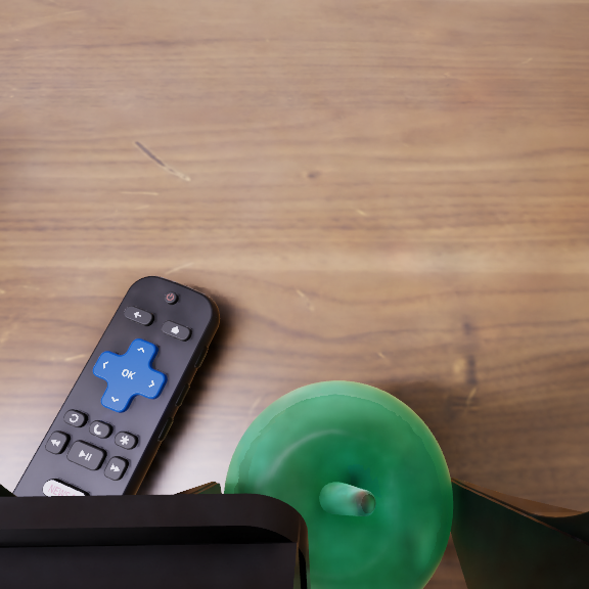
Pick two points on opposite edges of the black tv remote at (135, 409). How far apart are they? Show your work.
Actual size ≈ 4.2 cm
Edge pixels: (78, 376), (169, 428)
Apparent size = √((169 − 78)² + (428 − 376)²) = 105 px
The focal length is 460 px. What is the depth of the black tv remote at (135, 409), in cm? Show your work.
Depth = focal length × actual size ÷ apparent size = 460 × 4.2 ÷ 105 = 18.4 cm
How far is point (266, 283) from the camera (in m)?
0.220
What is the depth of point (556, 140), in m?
0.249
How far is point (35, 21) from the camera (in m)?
0.267
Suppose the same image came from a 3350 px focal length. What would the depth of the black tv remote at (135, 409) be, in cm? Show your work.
Depth = focal length × actual size ÷ apparent size = 3350 × 4.2 ÷ 105 = 134.0 cm
